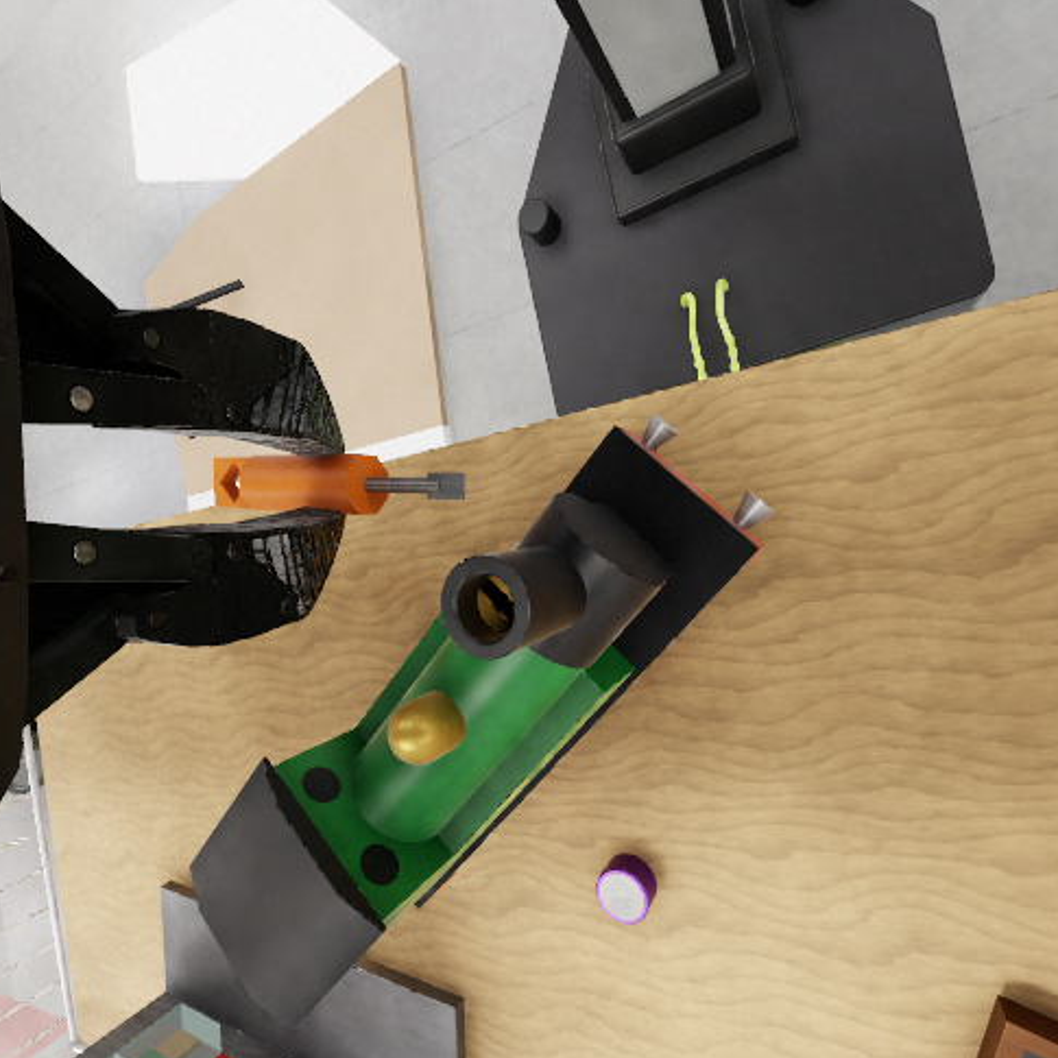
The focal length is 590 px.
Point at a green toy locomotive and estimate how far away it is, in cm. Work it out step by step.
Location: (299, 906)
Endpoints: (222, 951), (632, 528)
Size in the image = sqrt((632 - 222)**2 + (951 - 528)**2) = 589 px
True size ~ 14.1 cm
Depth = focal length * true size / size in the image = 590 * 14.1 / 589 = 14.1 cm
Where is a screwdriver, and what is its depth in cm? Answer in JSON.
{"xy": [361, 485], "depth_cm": 18.3}
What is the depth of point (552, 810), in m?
0.208
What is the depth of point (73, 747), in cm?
34.4
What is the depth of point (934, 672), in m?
0.156
